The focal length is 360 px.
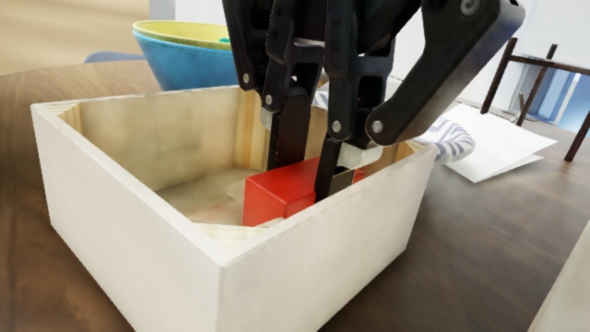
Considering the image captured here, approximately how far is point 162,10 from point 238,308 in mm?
2082

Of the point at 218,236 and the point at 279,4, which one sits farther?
the point at 279,4

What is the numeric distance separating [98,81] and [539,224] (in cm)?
46.3

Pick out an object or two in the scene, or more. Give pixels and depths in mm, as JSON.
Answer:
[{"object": "dark stand", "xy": [509, 51], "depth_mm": 384}, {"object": "yellow bowl", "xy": [165, 31], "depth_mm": 436}]

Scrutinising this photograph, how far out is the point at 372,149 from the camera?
0.491ft

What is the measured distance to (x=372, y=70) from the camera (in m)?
0.144

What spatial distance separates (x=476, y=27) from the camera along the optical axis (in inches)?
4.02

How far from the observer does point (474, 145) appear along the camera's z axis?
0.867ft

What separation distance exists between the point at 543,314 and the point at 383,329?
0.062 meters

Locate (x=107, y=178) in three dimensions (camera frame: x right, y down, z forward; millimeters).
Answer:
(-59, 4, 112)

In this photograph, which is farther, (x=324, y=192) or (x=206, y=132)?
(x=206, y=132)

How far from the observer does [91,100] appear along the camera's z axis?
0.167 meters

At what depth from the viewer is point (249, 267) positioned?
0.284 feet

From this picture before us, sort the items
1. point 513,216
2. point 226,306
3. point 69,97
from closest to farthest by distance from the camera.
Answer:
point 226,306, point 513,216, point 69,97

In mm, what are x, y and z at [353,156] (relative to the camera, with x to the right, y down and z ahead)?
(24, -4, 149)

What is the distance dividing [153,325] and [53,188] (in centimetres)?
8.5

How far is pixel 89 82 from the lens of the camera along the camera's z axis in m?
0.417

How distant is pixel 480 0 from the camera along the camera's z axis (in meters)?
0.100
